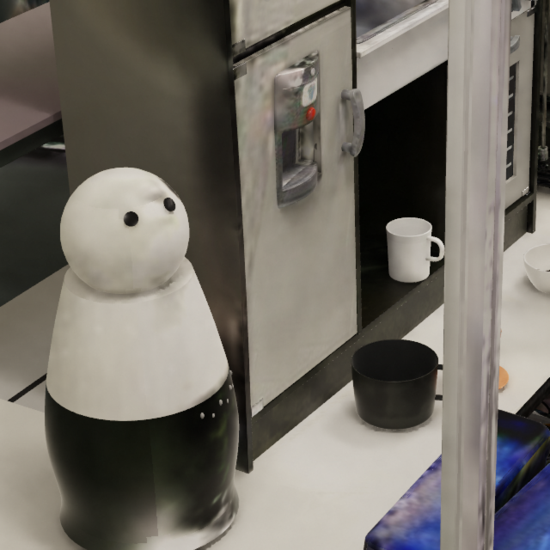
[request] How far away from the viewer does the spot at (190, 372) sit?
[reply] 6.8 feet.
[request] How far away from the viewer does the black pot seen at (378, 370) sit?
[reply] 8.2 feet.
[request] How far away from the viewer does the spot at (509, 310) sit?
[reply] 8.9 feet.
